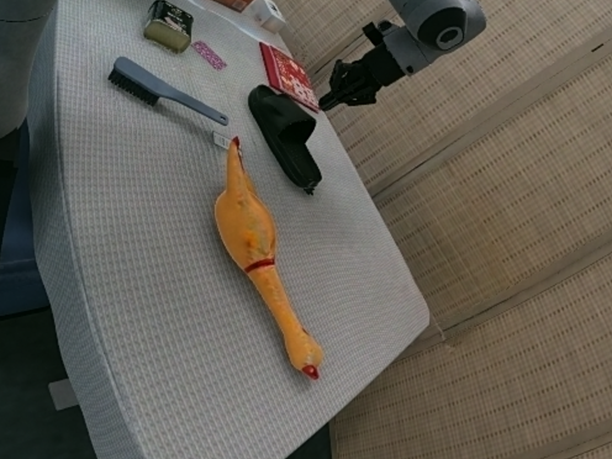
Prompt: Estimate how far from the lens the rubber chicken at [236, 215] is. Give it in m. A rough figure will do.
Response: About 0.48 m

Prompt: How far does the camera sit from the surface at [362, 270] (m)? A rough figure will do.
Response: About 0.75 m

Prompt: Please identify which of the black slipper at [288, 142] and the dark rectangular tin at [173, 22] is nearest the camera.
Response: The dark rectangular tin

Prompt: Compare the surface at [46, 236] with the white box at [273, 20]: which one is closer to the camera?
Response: The surface at [46, 236]

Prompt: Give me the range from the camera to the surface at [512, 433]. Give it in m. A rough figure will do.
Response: About 0.83 m

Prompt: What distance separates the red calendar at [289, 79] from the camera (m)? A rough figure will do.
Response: About 0.98 m

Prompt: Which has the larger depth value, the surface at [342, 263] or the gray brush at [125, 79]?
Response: The surface at [342, 263]

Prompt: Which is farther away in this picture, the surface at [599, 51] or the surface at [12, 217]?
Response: The surface at [599, 51]

